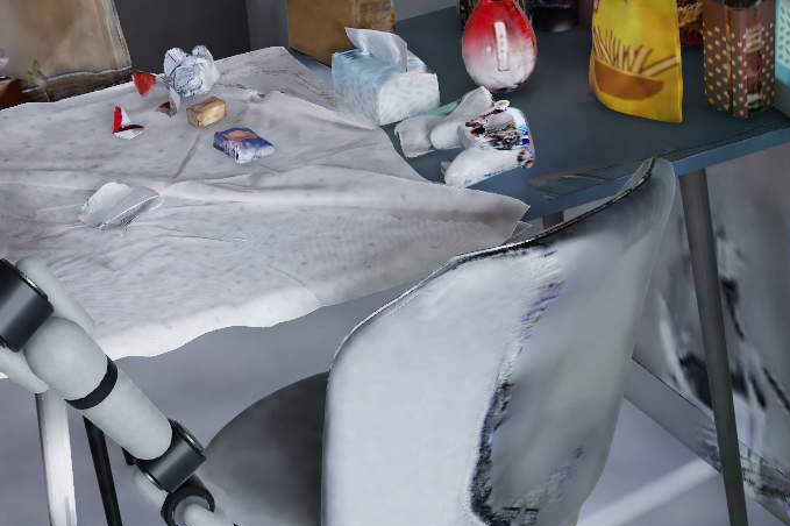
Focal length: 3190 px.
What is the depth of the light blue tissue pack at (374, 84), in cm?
431.8
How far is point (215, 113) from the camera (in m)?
4.181
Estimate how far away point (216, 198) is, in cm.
397.7
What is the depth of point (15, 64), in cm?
459.2
